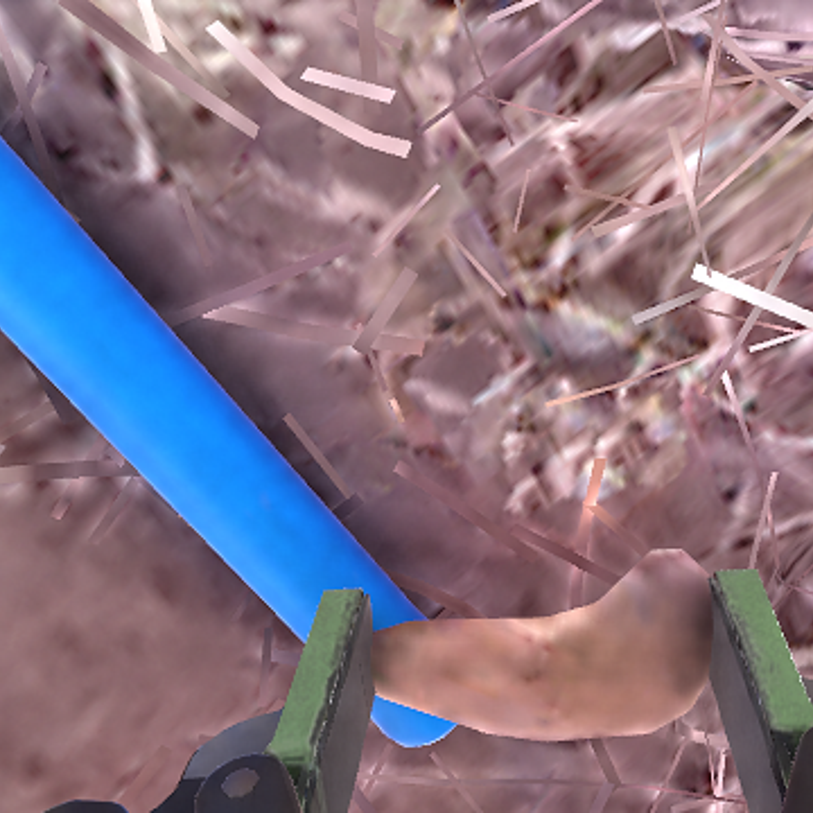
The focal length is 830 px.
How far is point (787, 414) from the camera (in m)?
0.229
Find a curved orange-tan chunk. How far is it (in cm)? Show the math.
Location: (534, 676)
Edges: (417, 708), (713, 624)
Apparent span = sqrt((713 - 417)^2 + (708 - 624)^2) = 308 px
Actual span: about 5.7 cm
Distance from the camera = focal length * actual span / apparent span = 830 * 5.7 / 308 = 15.4 cm
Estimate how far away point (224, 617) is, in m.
0.236
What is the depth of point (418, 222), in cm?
20.4
